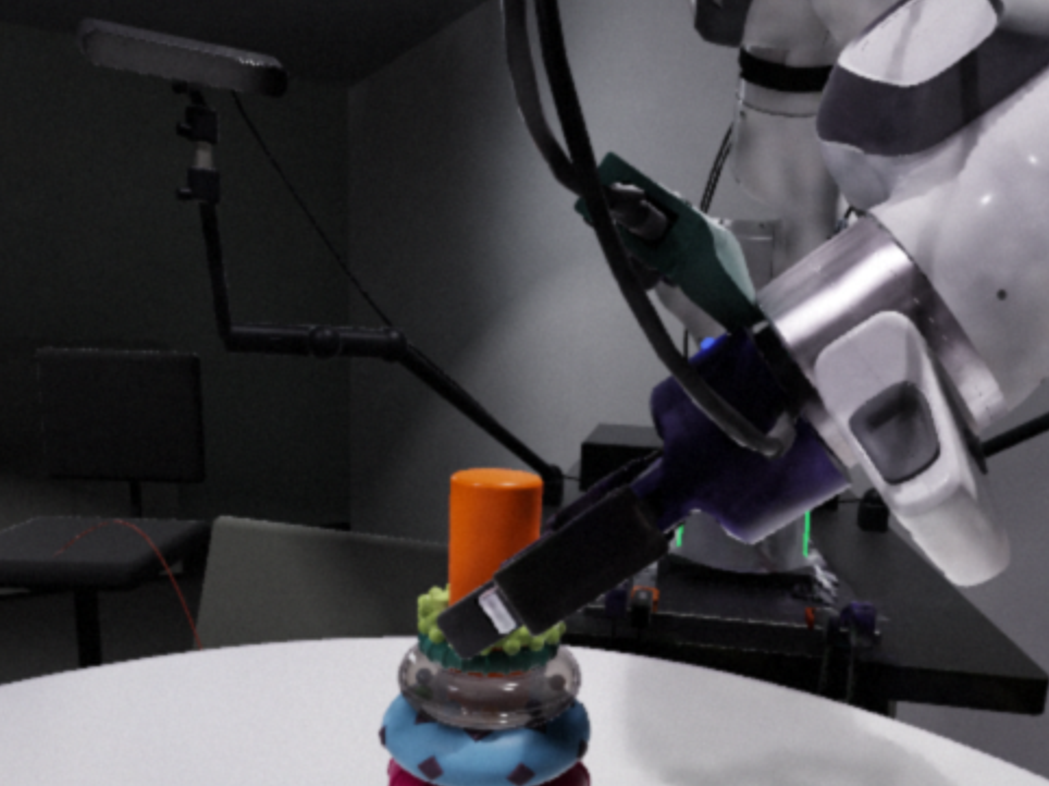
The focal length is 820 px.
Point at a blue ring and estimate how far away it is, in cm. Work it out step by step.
Location: (479, 760)
Edge pixels: (381, 740), (587, 748)
Size in pixels = √((587 − 381)² + (748 − 740)²) = 206 px
Physical size ≈ 9.0 cm
Distance = focal length × physical size / size in pixels = 820 × 9.0 / 206 = 35.8 cm
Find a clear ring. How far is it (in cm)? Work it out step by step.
Location: (490, 699)
Edge pixels: (398, 686), (578, 688)
Size in pixels = √((578 − 398)² + (688 − 686)²) = 180 px
Physical size ≈ 7.9 cm
Distance = focal length × physical size / size in pixels = 820 × 7.9 / 180 = 36.0 cm
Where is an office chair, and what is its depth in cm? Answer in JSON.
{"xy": [125, 547], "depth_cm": 192.7}
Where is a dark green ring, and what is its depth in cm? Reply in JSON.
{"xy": [438, 654], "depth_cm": 35.0}
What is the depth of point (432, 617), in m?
0.349
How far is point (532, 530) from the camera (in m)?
0.352
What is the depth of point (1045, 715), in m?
1.683
